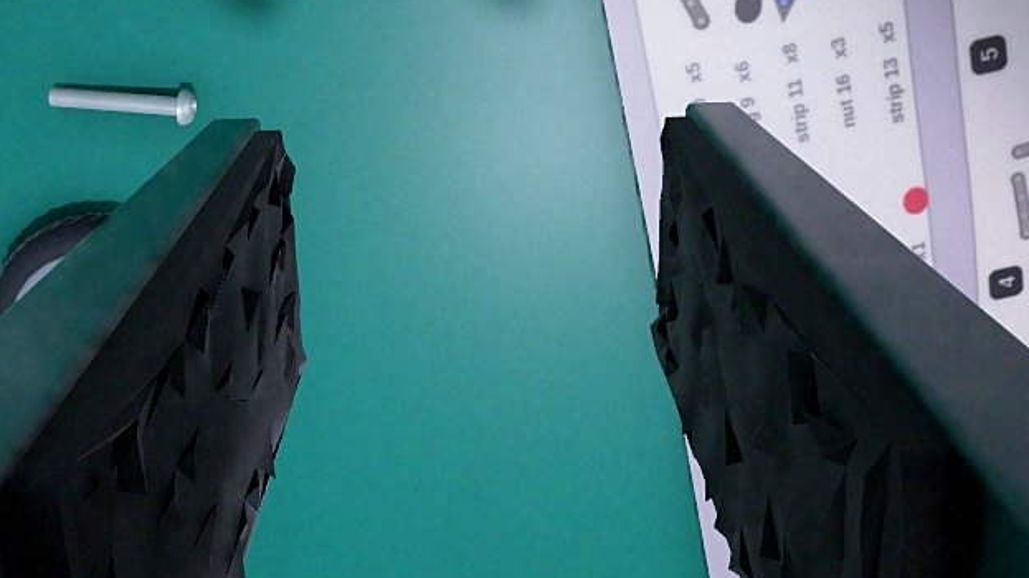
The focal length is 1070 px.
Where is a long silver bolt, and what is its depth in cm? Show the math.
Position in the image: (165, 103)
Edge pixels: (51, 105), (196, 107)
Apparent size = sqrt((196 - 51)**2 + (107 - 105)**2) = 145 px
True size ~ 2.2 cm
Distance = focal length * true size / apparent size = 1070 * 2.2 / 145 = 16.2 cm
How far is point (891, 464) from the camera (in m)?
0.041
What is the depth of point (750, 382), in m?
0.061
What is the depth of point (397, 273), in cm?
17.8
